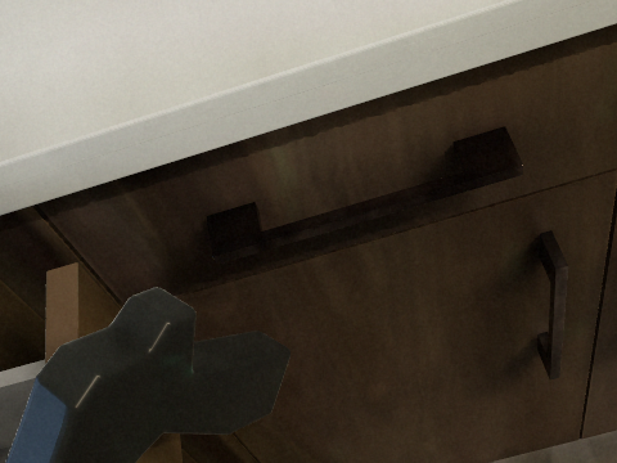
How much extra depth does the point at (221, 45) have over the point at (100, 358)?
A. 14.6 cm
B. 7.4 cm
A.
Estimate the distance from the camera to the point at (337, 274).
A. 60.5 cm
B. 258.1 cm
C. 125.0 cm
A.
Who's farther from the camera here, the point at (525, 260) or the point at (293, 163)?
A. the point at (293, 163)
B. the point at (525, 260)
B.
